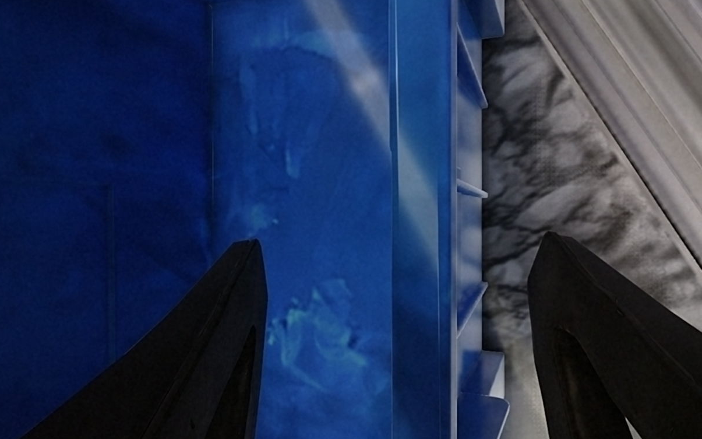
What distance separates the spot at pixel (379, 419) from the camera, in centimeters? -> 21.9
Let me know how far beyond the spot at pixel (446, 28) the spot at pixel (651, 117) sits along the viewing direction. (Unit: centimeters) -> 13.1
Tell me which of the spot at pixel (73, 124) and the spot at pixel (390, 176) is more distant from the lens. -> spot at pixel (390, 176)
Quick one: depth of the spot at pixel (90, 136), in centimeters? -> 19.0
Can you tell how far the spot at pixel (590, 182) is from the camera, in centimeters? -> 19.0
